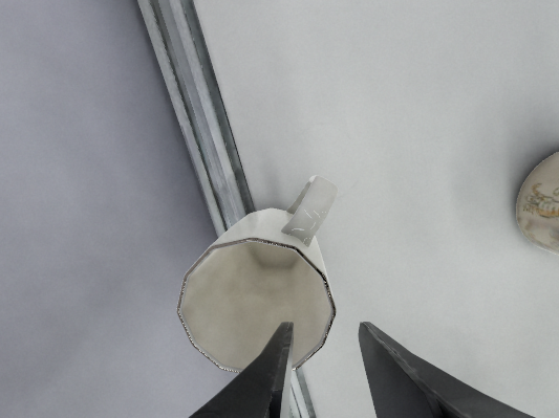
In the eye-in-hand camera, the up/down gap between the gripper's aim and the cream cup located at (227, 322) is 41 millimetres down.
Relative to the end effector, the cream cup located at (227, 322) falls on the left.
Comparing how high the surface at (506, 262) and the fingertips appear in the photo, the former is higher.
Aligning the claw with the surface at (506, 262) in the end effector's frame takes 199 millimetres to the right and 67 millimetres down.
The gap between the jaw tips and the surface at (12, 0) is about 232 millimetres.
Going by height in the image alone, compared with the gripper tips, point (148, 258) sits higher.
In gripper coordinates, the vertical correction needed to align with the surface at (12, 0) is 134 millimetres up.
